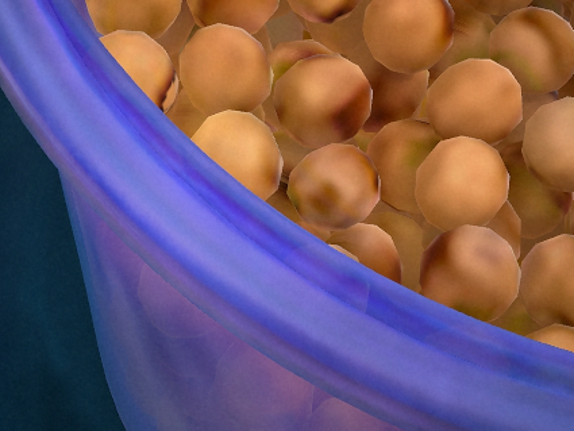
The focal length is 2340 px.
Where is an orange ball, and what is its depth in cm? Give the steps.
Location: (474, 169)
Opposite edges: (414, 189), (508, 175)
Size in the image = √((508 − 414)² + (189 − 175)²) = 95 px
Real size ≈ 1.7 cm
Distance from the camera = focal length × real size / size in the image = 2340 × 1.7 / 95 = 41.9 cm
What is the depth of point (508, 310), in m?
0.410
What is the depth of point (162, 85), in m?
0.403
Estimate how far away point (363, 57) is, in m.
0.434
